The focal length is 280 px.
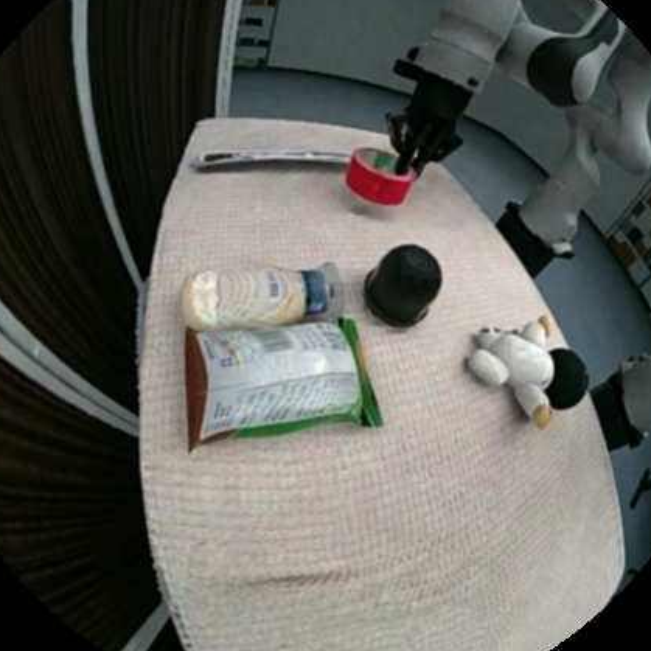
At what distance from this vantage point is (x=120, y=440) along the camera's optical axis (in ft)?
1.689

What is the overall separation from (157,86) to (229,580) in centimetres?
99.4

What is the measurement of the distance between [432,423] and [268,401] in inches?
6.77

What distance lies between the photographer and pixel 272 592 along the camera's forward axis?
0.149 meters

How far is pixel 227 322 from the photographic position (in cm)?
22.3

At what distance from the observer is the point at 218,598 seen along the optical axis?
0.452 ft

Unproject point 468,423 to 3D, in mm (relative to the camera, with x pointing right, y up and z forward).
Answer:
(153, -108, 267)

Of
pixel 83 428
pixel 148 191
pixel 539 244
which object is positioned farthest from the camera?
pixel 148 191

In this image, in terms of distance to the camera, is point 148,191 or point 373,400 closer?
point 373,400

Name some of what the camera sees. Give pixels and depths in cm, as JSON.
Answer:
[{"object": "white flat panel", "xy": [204, 157], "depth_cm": 35.9}, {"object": "black cup", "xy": [412, 294], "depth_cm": 26.3}, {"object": "snack bag", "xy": [263, 376], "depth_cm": 18.6}, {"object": "red tape roll", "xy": [370, 174], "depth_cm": 33.9}]

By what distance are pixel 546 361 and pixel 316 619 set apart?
353mm

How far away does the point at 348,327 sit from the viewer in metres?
0.273

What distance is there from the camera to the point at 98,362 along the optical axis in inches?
19.22

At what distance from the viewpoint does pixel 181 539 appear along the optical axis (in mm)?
159

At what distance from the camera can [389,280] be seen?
26.8 centimetres

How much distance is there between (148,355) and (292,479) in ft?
0.561

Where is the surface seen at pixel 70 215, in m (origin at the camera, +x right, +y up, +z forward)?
(-0.519, 0.211, 0.376)

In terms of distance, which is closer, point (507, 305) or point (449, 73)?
point (449, 73)
